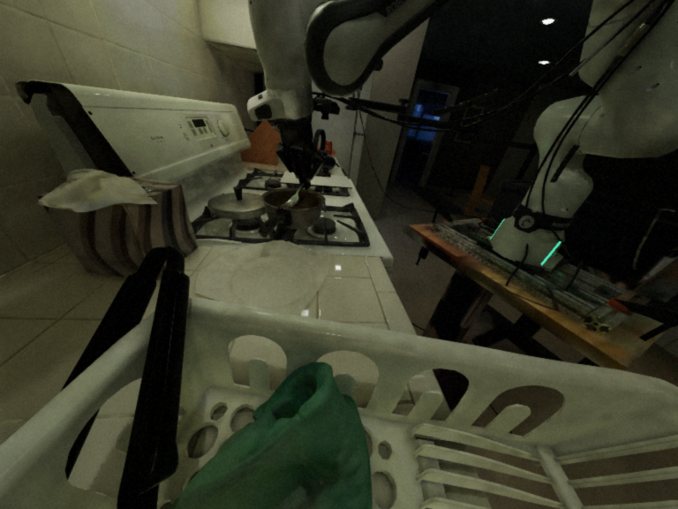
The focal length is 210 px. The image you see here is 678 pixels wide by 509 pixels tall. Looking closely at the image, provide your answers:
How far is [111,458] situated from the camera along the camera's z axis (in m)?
0.173

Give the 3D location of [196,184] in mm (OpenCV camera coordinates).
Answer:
(-446, -219, 644)

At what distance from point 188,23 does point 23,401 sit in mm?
1071

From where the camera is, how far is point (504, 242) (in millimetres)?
602

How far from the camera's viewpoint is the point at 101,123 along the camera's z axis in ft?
1.085

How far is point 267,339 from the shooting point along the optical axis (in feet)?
0.921

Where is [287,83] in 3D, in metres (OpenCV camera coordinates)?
(-0.090, -0.299, 0.361)

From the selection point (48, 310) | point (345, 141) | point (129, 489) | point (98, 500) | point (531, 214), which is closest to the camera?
point (129, 489)

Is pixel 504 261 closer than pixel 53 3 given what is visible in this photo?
No

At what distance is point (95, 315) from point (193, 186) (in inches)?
18.57

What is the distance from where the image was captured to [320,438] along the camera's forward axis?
13.7 cm

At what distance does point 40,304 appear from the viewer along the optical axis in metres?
0.279

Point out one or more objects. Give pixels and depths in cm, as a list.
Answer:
- black kitchen utensil (146, 447): 11.1 cm
- grate (277, 236): 51.7 cm
- white dish rack (590, 407): 17.3 cm

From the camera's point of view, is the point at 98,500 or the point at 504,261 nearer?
the point at 98,500

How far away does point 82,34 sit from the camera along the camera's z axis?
392 mm

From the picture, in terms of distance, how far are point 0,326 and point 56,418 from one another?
0.987 ft

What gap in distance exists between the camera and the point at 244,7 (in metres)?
0.759

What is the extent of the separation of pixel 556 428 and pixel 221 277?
458 millimetres
